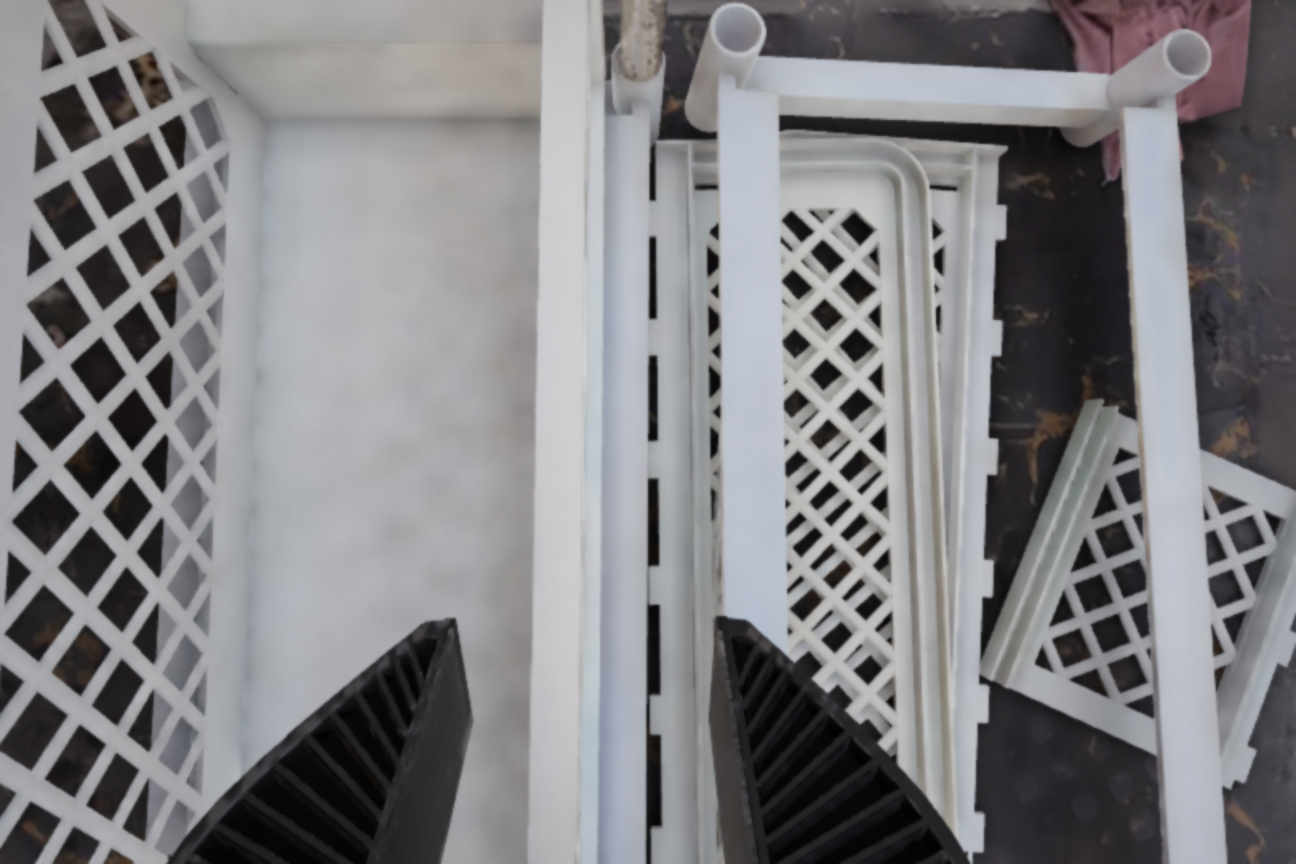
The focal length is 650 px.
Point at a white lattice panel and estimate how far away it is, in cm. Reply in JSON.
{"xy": [925, 695], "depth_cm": 26.0}
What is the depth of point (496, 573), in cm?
24.6
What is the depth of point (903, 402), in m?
0.275
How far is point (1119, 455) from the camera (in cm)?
28.4
